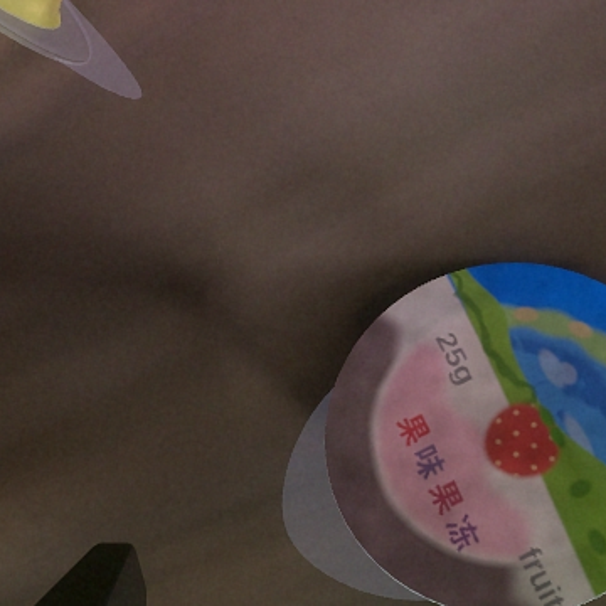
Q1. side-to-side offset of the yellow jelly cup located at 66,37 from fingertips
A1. Left 4.1 centimeters.

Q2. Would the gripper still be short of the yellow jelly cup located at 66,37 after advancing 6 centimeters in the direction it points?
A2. No.

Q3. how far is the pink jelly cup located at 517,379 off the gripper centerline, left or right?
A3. Right 0.8 centimeters.

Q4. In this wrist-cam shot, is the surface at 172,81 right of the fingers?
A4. No.

